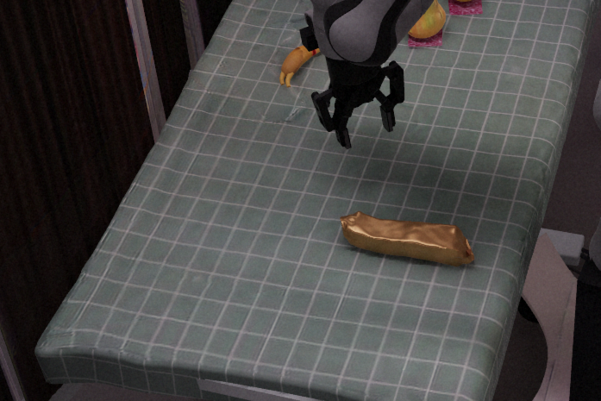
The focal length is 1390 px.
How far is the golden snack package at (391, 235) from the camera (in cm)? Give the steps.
True size ≈ 18.4 cm
Edges: (342, 227), (471, 248)
Size in the image = √((471 − 342)² + (248 − 227)²) = 131 px
Depth = focal length × true size ÷ size in the image = 1390 × 18.4 ÷ 131 = 195.2 cm
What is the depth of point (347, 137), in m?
2.02
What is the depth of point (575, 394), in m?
2.07
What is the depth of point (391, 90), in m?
2.03
